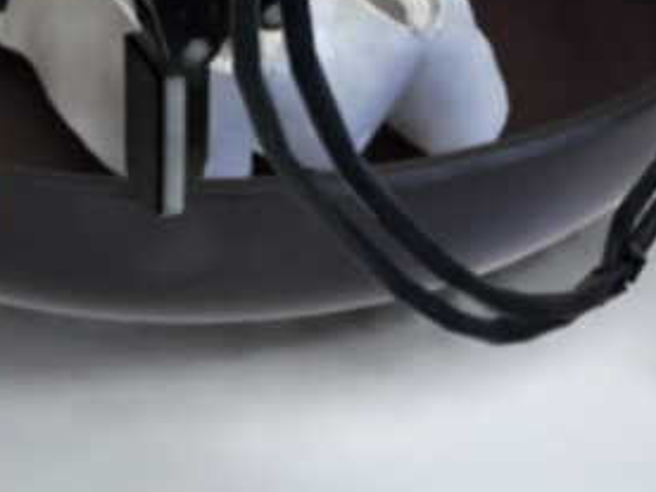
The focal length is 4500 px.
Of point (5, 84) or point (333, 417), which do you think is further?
point (5, 84)

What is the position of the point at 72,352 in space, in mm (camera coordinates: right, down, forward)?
(-62, 26, 1099)

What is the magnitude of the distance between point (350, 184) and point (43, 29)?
0.420 metres

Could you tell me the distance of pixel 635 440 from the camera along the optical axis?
41.90 inches

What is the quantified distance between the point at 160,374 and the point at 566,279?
0.110 meters

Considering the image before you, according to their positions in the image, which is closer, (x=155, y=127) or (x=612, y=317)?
(x=155, y=127)

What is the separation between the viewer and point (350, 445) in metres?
1.062

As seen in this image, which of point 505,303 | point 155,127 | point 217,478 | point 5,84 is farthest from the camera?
point 5,84

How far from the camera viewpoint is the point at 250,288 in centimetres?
107.9

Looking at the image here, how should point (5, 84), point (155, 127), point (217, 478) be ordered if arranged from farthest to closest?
1. point (5, 84)
2. point (217, 478)
3. point (155, 127)

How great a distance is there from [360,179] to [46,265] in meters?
0.311

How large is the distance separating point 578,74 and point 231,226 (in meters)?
0.185

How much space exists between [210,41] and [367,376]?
163 millimetres

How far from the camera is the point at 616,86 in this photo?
1209mm

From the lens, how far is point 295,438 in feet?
3.495

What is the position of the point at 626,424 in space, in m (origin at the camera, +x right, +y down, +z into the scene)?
(0.071, 0.042, 1.071)

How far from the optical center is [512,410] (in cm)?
107.6

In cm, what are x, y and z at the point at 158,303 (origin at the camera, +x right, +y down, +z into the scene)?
(-4.1, 1.4, 108.5)

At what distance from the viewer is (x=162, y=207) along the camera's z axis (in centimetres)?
97.0

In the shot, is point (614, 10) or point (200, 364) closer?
point (200, 364)

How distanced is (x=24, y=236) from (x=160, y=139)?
11.7 cm

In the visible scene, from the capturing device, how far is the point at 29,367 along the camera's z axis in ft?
3.588

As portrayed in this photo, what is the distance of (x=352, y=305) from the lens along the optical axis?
3.621ft
